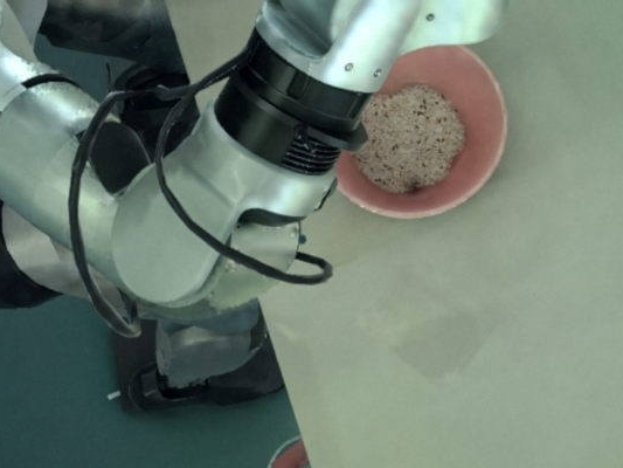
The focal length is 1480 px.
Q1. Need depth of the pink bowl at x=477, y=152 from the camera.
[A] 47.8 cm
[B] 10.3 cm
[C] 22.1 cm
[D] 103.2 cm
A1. [D] 103.2 cm

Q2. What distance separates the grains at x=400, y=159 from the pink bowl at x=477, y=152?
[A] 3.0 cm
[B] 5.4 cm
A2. [B] 5.4 cm

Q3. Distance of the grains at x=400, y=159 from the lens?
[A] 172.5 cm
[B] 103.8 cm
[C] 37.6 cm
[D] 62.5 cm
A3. [B] 103.8 cm

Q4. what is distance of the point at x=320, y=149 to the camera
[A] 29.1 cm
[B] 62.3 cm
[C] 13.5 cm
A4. [B] 62.3 cm

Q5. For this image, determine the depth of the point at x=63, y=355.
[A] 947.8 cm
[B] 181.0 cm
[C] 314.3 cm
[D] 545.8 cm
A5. [B] 181.0 cm

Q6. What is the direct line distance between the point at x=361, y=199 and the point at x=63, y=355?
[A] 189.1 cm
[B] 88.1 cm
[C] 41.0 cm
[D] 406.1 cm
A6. [B] 88.1 cm

